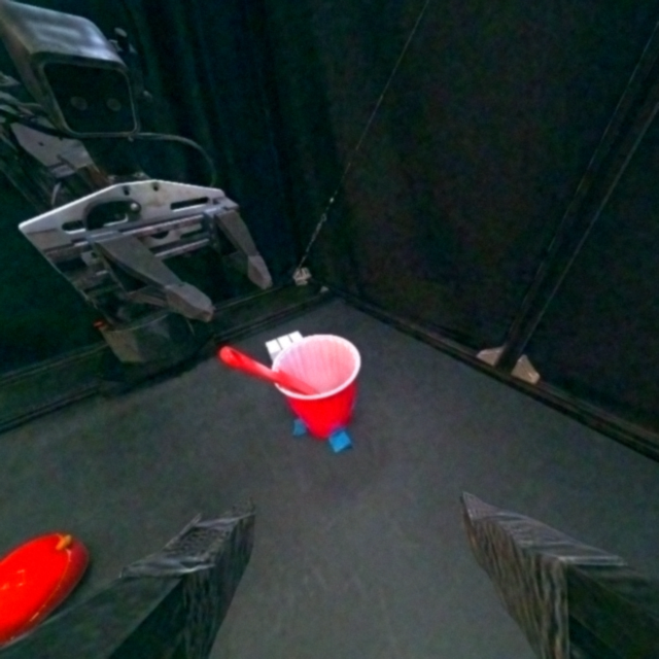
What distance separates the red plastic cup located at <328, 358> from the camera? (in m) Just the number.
0.292
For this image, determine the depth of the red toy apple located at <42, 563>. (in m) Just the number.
0.166
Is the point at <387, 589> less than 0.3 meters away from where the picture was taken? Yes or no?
Yes.
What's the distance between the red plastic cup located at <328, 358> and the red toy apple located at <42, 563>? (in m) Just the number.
0.295
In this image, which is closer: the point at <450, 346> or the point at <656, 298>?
point at <656, 298>
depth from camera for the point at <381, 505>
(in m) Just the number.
0.216
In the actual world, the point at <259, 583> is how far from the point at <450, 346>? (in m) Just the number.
0.383
